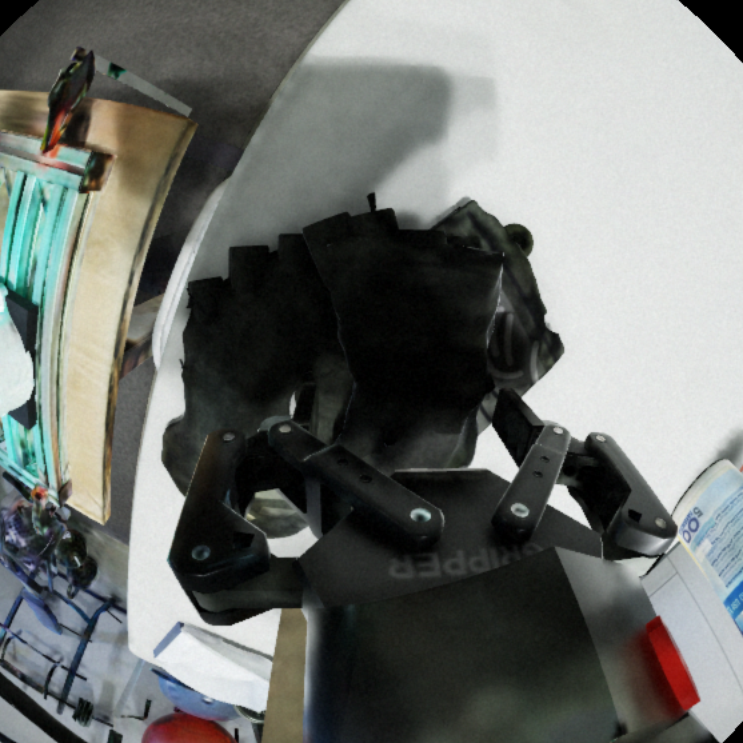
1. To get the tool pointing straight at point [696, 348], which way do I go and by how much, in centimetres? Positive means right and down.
+23.8, -2.7
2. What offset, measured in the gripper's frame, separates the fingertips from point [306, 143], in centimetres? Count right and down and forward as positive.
-4.8, -12.1, +1.6
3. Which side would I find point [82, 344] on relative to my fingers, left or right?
left
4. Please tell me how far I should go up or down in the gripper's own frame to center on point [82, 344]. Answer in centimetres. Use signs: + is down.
+1.6
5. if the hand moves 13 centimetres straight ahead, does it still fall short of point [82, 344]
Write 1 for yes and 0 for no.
1
